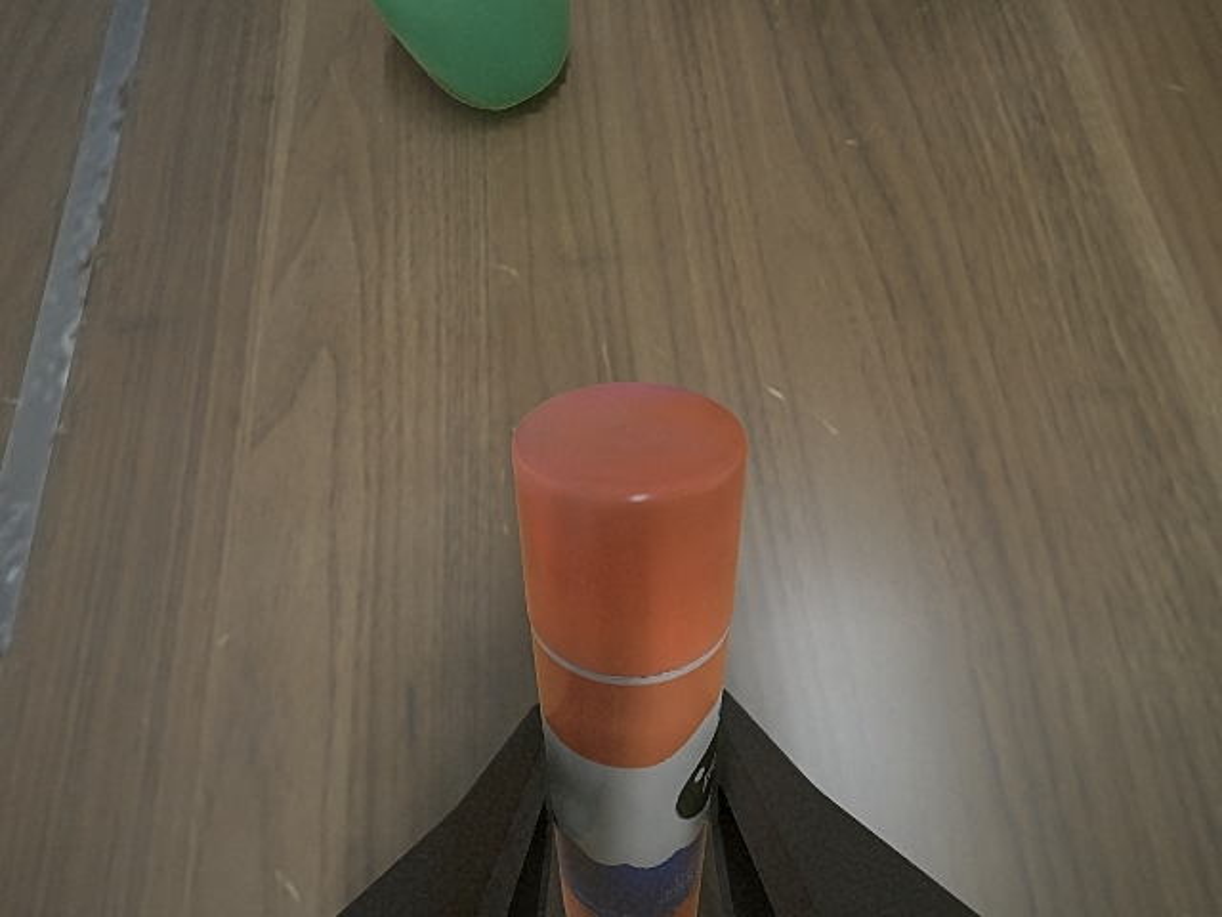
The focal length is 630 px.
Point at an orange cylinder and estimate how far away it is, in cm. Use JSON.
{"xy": [629, 495], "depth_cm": 6.0}
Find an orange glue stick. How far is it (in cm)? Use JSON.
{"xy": [608, 776], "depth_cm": 8.3}
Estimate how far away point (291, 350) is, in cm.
20.9
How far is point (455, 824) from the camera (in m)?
0.07
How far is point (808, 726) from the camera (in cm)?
15.5
